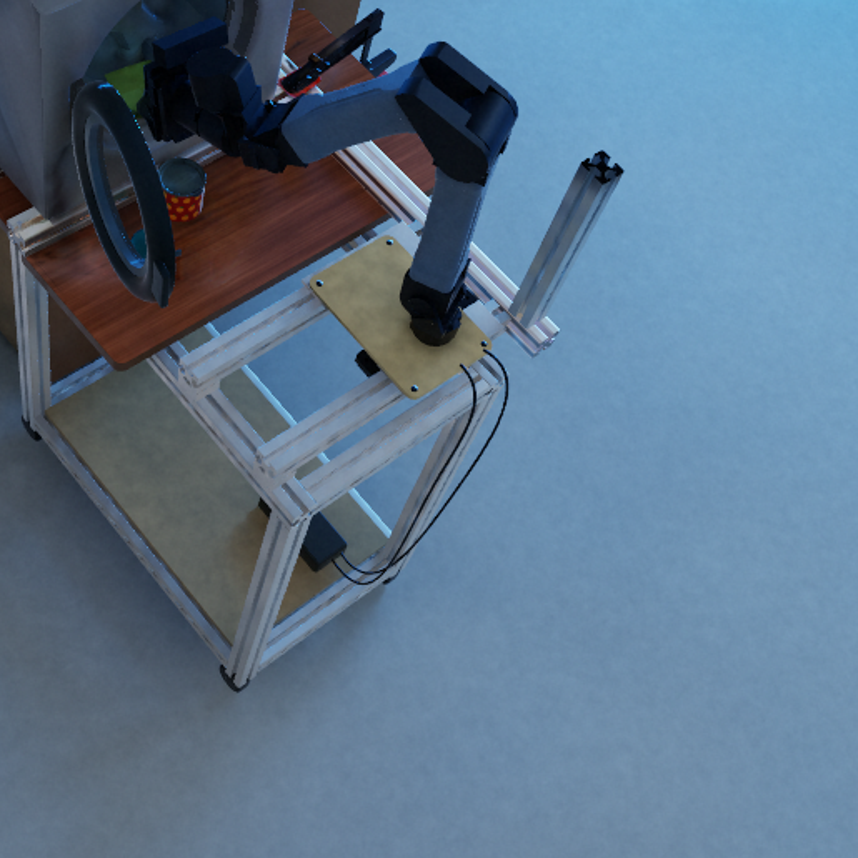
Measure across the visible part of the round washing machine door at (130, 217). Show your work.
Actual span ≈ 24.8 cm
Opposite edges: (90, 82), (156, 303)
Apparent span = sqrt((156 - 90)^2 + (303 - 82)^2) = 231 px
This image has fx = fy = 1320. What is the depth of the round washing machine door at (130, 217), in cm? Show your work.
Distance = focal length * actual span / apparent span = 1320 * 24.8 / 231 = 141.7 cm
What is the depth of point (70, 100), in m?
1.566
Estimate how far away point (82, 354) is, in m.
2.462
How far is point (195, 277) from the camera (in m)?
1.738
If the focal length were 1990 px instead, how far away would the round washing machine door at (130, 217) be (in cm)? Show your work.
Distance = focal length * actual span / apparent span = 1990 * 24.8 / 231 = 213.6 cm
